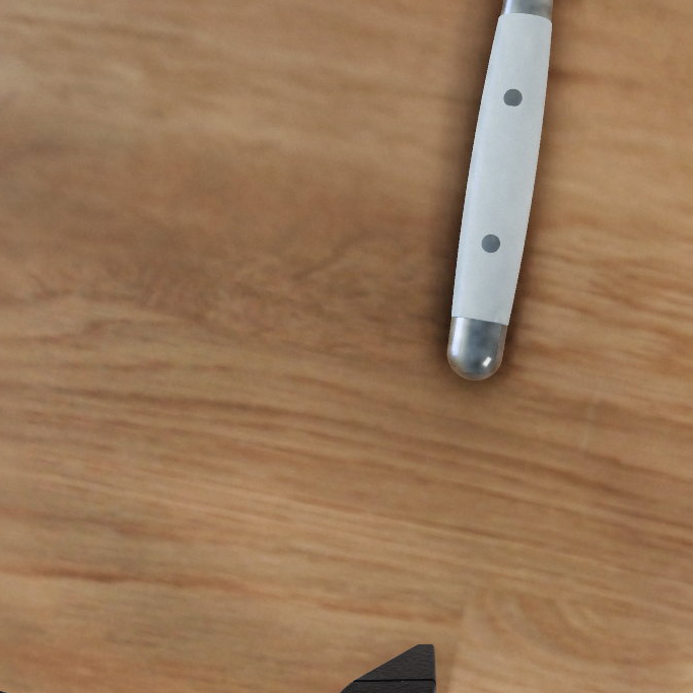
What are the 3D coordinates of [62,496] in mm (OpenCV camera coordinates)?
(-72, 38, 216)

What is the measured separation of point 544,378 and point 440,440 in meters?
0.030

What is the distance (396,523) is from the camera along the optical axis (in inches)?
8.07

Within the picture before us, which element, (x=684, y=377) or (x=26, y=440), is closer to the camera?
(x=684, y=377)

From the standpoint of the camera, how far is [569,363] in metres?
0.200

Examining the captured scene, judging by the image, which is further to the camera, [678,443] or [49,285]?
[49,285]

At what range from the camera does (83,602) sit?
0.705 feet

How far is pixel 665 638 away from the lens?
196mm

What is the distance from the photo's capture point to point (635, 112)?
19.9 centimetres

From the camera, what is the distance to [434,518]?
204 mm

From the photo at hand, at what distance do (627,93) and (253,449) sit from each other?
131 millimetres

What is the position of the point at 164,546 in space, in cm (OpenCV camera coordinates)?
(-4.5, 5.0, 21.2)

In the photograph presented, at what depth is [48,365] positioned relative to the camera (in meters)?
0.217

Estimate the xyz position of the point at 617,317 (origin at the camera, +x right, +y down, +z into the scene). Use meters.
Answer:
(0.068, -0.007, 0.199)

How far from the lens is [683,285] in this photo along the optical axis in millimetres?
197

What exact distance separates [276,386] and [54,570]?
2.87 inches

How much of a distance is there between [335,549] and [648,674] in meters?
0.082

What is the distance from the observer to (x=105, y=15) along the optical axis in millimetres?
217

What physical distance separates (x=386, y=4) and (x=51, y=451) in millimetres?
144
